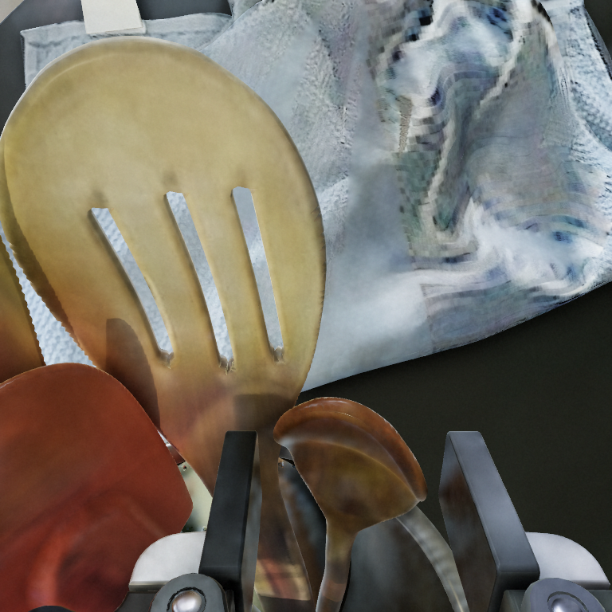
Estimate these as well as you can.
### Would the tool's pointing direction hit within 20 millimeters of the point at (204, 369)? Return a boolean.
False

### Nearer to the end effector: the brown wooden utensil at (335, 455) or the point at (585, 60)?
brown wooden utensil at (335, 455)

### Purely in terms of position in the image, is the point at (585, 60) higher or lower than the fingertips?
Higher

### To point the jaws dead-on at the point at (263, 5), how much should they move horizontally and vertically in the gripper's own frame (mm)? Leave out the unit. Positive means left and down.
[37, -108]

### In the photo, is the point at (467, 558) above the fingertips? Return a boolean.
False

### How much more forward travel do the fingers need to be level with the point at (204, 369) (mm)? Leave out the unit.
9

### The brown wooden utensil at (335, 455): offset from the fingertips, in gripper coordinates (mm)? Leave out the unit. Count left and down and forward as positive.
[3, 11, 12]

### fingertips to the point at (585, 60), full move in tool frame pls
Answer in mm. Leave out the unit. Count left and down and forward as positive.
[-192, -76, 326]

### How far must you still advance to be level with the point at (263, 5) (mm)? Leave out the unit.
282

